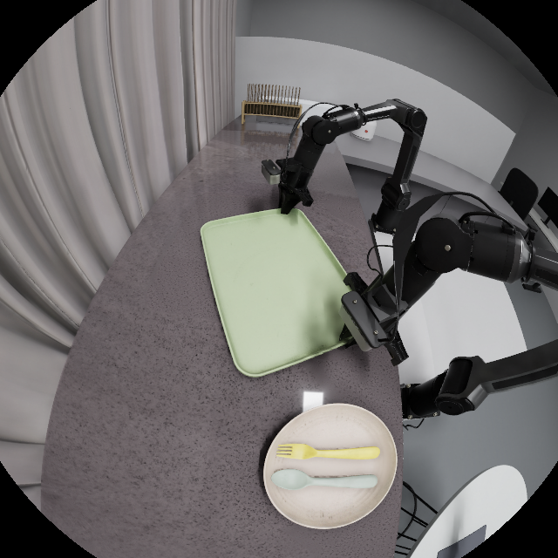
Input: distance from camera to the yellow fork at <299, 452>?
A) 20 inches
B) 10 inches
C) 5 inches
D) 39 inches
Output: B) 10 inches
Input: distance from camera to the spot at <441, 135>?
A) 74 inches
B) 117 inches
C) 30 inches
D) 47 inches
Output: D) 47 inches
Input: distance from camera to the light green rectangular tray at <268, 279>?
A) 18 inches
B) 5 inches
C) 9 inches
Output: A) 18 inches
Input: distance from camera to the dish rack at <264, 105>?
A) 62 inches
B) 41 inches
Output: B) 41 inches
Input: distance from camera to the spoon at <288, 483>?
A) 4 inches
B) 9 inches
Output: B) 9 inches
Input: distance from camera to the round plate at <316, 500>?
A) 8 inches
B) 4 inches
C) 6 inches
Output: A) 8 inches
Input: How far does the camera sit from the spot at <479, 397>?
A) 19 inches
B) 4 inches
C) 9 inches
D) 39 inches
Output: C) 9 inches
